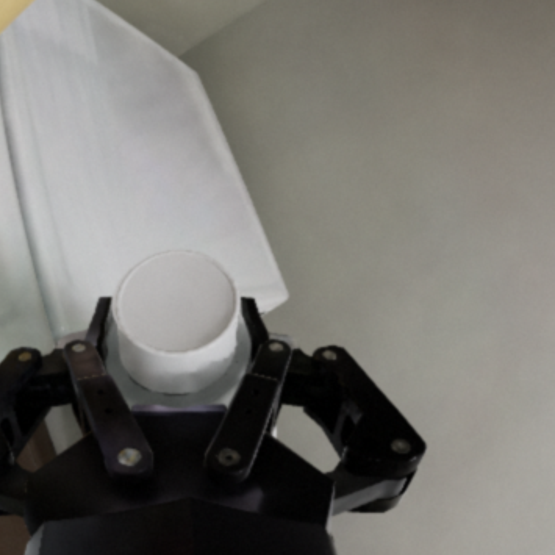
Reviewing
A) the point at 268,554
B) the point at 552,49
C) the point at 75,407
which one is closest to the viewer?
the point at 268,554

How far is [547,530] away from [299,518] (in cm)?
128.8

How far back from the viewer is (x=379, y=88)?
1.047 metres

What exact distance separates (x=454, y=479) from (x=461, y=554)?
0.245 metres

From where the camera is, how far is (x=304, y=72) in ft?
3.611

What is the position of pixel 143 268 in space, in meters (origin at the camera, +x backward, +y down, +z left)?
(-0.162, -0.003, 0.049)

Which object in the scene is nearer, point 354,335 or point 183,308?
point 183,308

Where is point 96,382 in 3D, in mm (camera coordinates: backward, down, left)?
(-130, 34, 53)

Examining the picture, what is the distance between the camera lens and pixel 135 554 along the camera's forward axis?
68 millimetres

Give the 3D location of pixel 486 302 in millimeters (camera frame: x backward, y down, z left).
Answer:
(-1006, 74, -491)

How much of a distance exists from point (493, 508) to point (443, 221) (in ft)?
2.439

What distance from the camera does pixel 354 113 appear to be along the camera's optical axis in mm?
1071

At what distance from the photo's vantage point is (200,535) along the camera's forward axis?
71mm

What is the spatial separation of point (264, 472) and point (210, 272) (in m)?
0.076

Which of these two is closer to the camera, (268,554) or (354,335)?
(268,554)

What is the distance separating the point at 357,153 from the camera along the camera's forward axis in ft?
3.533

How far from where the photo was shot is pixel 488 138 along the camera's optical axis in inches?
38.52

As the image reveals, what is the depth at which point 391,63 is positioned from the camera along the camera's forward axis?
3.386 feet

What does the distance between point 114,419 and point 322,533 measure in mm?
64

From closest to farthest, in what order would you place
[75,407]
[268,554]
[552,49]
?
[268,554], [75,407], [552,49]

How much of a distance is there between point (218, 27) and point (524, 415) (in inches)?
51.32

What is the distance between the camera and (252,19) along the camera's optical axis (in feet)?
3.710

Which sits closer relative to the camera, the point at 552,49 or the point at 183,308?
the point at 183,308
